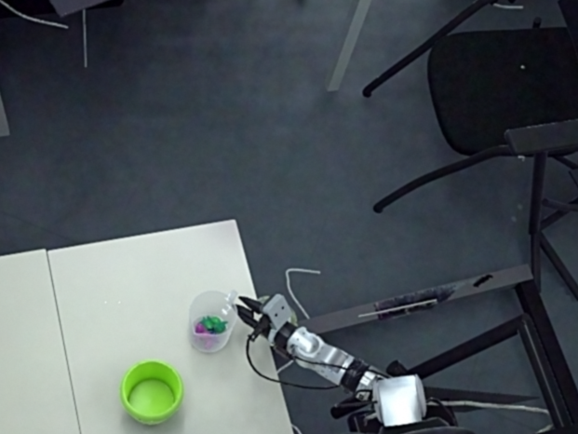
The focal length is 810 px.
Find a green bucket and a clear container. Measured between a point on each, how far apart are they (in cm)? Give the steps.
Green bucket: at (151, 382), depth ≈ 160.1 cm
Clear container: at (221, 301), depth ≈ 160.3 cm
Gap in the image plane ≈ 21.2 cm
Depth gap = 160.3 − 160.1 = 0.2 cm
Straight-line distance = √(gap in the image plane² + depth gap²) = √(21.2² + 0.2²) = 21.2 cm
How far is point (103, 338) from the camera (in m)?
1.621
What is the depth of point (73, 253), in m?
1.678
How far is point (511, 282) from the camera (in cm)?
254.8
